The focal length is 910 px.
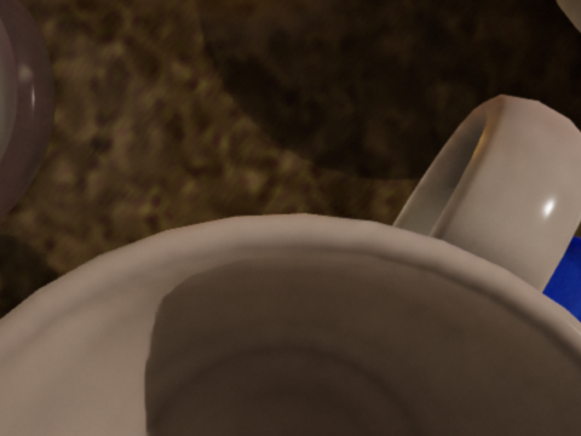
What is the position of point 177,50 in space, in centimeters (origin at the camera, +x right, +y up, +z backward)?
(-2.4, 3.6, -19.5)

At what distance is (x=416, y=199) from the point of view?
0.120 m

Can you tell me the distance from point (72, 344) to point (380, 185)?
106 mm

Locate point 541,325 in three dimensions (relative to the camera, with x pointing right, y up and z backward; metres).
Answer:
(0.022, -0.010, -0.082)

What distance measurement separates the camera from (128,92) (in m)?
0.195

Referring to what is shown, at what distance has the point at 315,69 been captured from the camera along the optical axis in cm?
19.5

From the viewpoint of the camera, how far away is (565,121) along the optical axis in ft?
0.315

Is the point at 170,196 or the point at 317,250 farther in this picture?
the point at 170,196

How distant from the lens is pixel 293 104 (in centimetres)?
19.5

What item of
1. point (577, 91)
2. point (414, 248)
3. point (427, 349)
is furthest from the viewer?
point (577, 91)

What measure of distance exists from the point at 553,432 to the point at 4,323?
0.207 ft

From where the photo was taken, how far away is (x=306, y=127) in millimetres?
195

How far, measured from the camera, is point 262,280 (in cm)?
11.2

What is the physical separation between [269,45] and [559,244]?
0.384 ft

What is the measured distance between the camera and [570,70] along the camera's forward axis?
0.636 feet

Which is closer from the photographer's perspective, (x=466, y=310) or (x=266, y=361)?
(x=466, y=310)

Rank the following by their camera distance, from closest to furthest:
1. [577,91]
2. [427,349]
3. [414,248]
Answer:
[414,248], [427,349], [577,91]

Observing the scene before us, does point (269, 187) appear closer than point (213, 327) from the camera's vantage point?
No

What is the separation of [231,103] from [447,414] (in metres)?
0.092

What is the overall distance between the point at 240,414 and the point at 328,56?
0.089 meters

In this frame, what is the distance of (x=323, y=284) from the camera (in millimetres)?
113

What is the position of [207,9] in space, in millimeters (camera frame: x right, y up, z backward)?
(-18, 45, -195)

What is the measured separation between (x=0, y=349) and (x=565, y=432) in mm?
62
